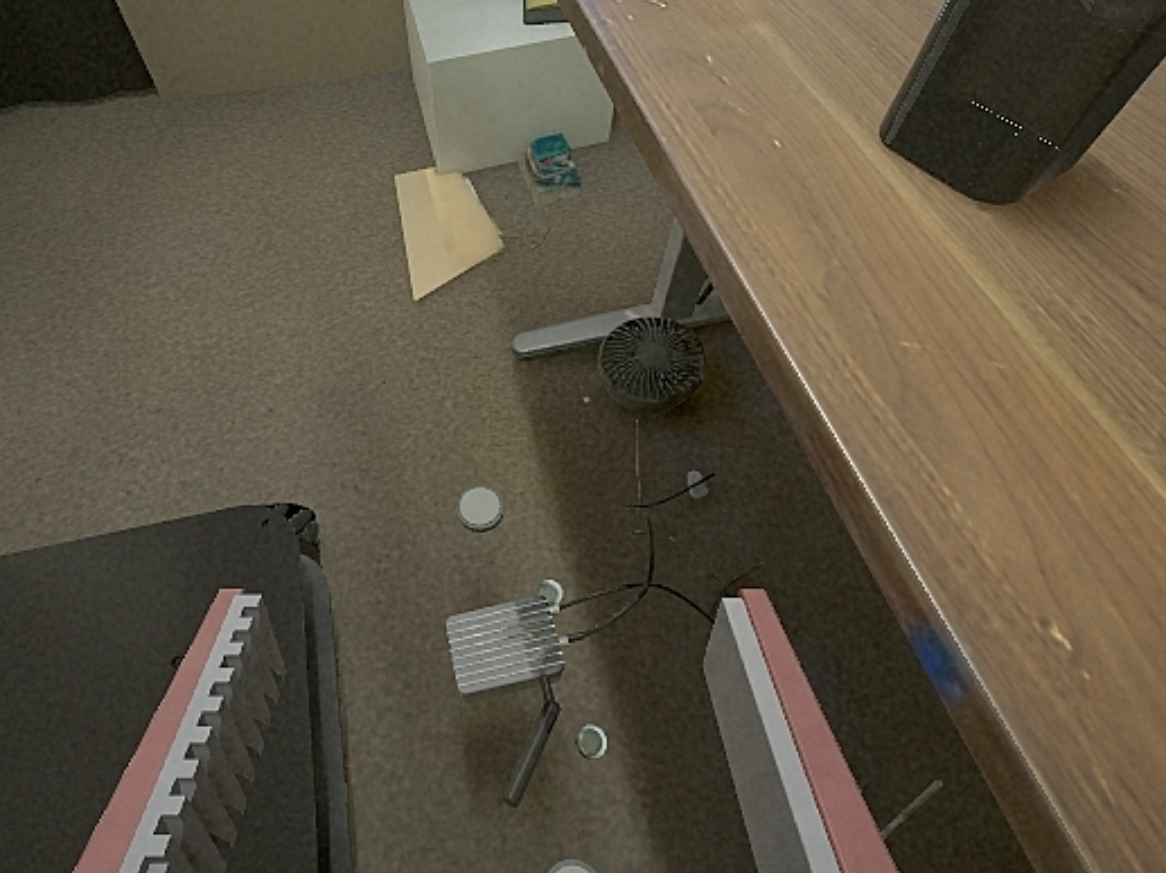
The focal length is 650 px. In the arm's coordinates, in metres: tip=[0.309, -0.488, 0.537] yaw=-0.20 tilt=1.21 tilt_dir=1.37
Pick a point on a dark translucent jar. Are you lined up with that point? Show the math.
Dark translucent jar: pixel (1047, 3)
Where the gripper would land if lowered vertically: (505, 801)
Gap right in the picture ≈ 0.236 m
Gap up in the picture ≈ 0.266 m
Picture right, in the arm's axes = (cos(yaw), sin(yaw)) = (cos(-0.20), sin(-0.20)) = (0.980, -0.199)
Picture up, in the arm's axes = (-sin(yaw), cos(yaw)) = (0.199, 0.980)
Move = gap right × picture right + gap up × picture up = 0.236 × (0.980, -0.199) + 0.266 × (0.199, 0.980) = (0.284, 0.214) m
Target = tip + move = (0.309, -0.488) + (0.284, 0.214) = (0.593, -0.274) m
Distance to move = √(0.284² + 0.214²) = 0.356 m
Lined up (within 0.02 m)? 0.356 ≥ 0.02, so no
